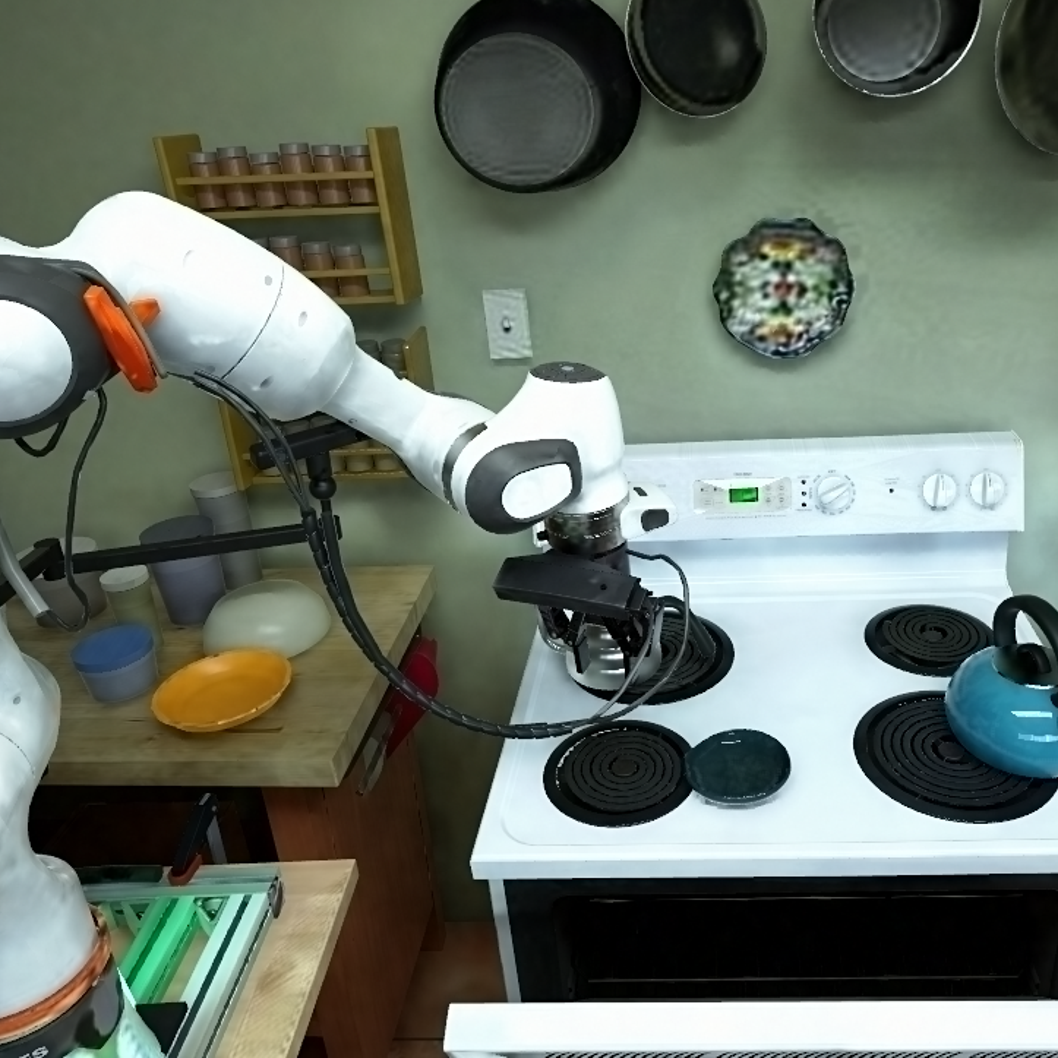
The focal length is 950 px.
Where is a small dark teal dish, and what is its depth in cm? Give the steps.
Position in the image: (738, 774)
Edges: (683, 766), (791, 766)
Size in the image = 791 − 683 = 108 px
Physical size ≈ 13.0 cm
Distance = focal length × physical size ÷ size in the image = 950 × 13.0 ÷ 108 = 114.4 cm
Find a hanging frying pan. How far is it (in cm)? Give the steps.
Position in the image: (531, 110)
Edges: (475, 178), (596, 4)
Size in the image = √((596 − 475)² + (178 − 4)²) = 212 px
Physical size ≈ 29.3 cm
Distance = focal length × physical size ÷ size in the image = 950 × 29.3 ÷ 212 = 131.3 cm
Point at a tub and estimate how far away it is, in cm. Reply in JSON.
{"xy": [129, 663], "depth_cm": 133.9}
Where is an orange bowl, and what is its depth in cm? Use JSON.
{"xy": [204, 688], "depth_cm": 137.0}
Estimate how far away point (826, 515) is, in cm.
146.9
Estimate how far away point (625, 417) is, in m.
1.600
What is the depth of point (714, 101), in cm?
132.0
